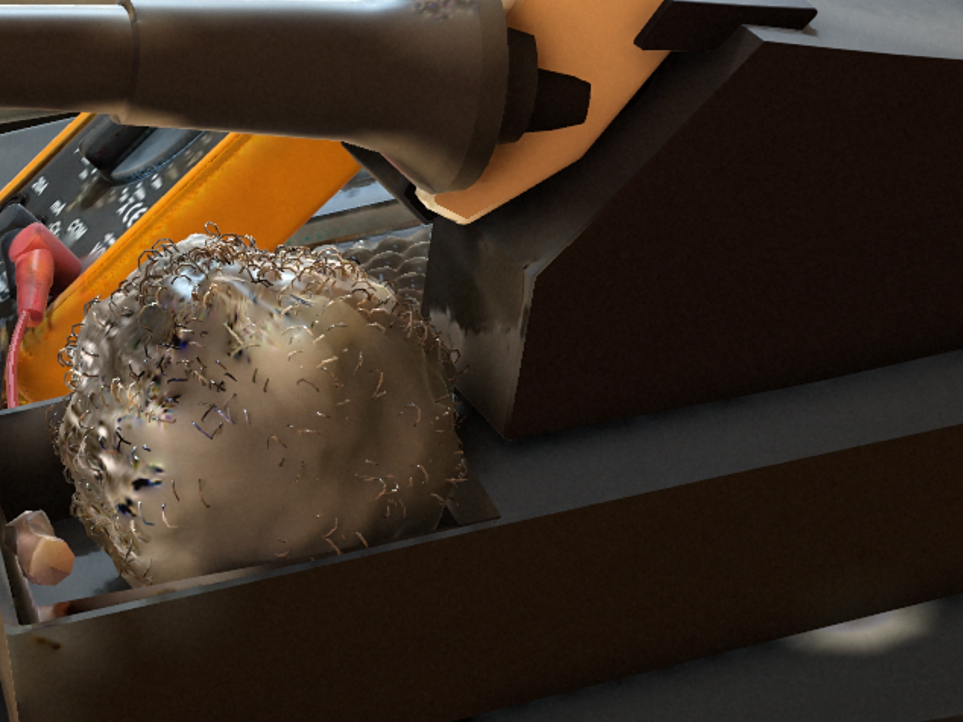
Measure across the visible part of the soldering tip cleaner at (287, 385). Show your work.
True size ~ 5.8 cm
Endpoints: (48, 425), (458, 358)
Size in the image = sqrt((458 - 48)**2 + (425 - 358)**2) = 415 px
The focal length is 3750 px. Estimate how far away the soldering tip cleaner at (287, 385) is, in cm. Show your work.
Depth = focal length * true size / size in the image = 3750 * 5.8 / 415 = 52.4 cm
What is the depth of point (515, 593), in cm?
49.4
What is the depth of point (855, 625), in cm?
50.8
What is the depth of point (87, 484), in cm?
49.7
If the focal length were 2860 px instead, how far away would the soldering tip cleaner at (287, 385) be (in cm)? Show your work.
Depth = focal length * true size / size in the image = 2860 * 5.8 / 415 = 40.0 cm
